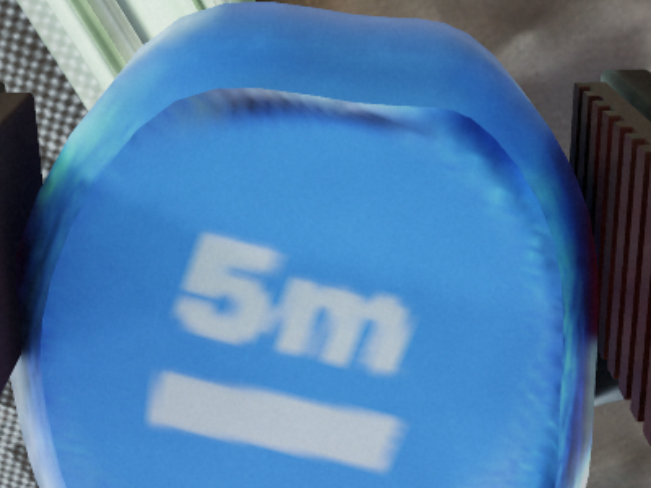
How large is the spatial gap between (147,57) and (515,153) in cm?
3.2

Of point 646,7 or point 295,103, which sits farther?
point 646,7

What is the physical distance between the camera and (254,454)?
0.114 m

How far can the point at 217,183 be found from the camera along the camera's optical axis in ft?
0.346

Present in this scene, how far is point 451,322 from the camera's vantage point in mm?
110

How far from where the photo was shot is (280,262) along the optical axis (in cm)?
10.8

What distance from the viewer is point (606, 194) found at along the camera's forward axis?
11.0cm

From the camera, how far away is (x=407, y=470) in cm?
11.4

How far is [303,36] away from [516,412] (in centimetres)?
3.9

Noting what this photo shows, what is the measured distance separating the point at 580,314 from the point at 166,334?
0.122 ft

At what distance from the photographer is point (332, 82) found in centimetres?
10.4

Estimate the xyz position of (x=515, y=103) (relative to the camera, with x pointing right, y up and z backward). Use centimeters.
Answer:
(1.6, 1.2, -10.6)

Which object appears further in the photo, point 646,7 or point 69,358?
point 646,7

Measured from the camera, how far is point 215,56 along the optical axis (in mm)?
104

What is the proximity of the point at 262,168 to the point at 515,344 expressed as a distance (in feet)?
0.090

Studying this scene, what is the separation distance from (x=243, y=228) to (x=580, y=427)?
37 millimetres

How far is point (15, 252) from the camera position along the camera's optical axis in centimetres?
11.2

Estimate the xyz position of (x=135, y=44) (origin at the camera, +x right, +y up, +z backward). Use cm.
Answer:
(-4.3, 4.5, -28.0)

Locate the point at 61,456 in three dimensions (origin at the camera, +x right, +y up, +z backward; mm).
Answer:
(-24, -20, -114)

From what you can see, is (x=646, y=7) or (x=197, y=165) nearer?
(x=197, y=165)
